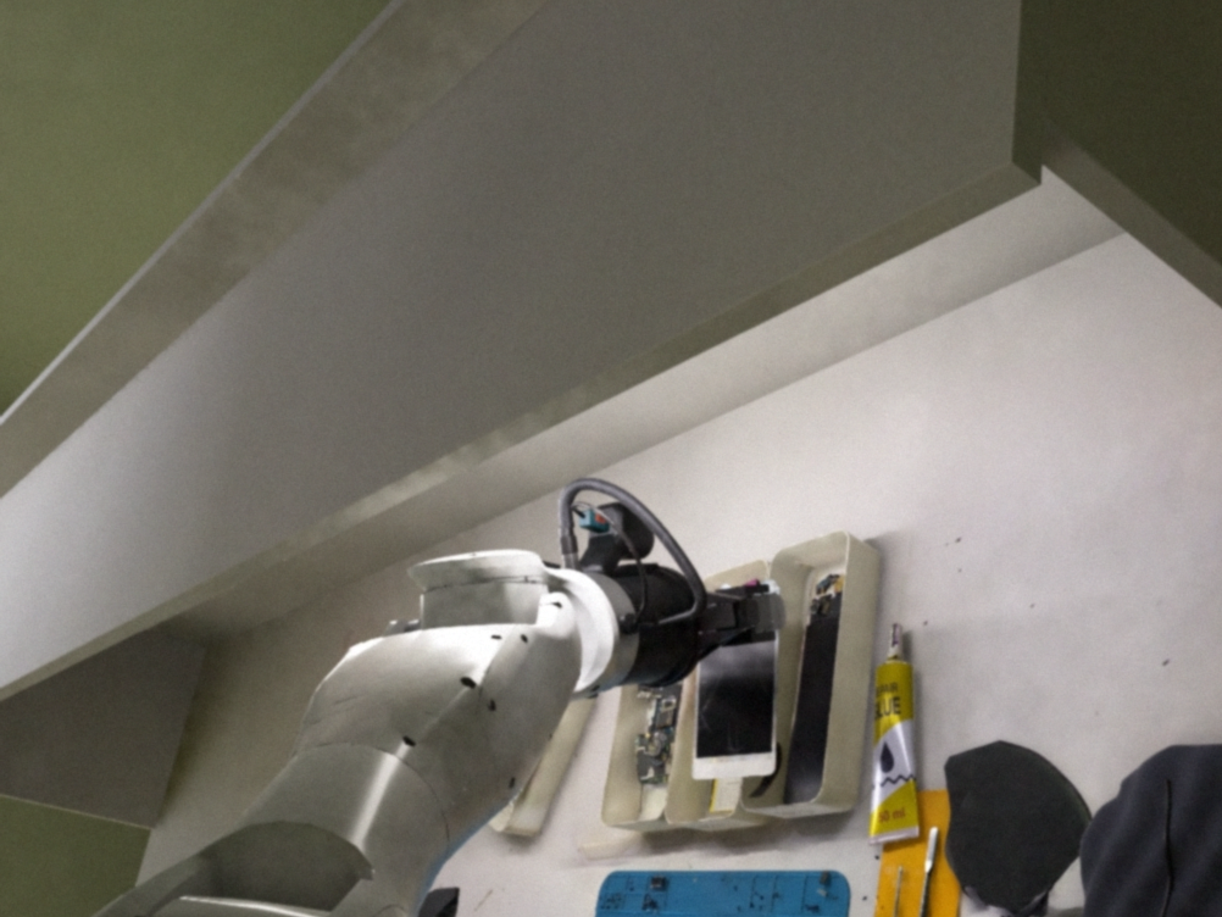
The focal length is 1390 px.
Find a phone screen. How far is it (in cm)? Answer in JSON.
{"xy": [742, 674], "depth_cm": 99.4}
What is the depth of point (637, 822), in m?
1.102
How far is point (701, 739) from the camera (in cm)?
99.8
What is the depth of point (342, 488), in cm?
81.0
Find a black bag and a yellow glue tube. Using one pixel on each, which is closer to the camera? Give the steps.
Black bag: pixel (1198, 863), depth ≈ 71.1 cm
Yellow glue tube: pixel (886, 793), depth ≈ 94.1 cm
Comparison: 71.1 < 94.1
Closer: black bag
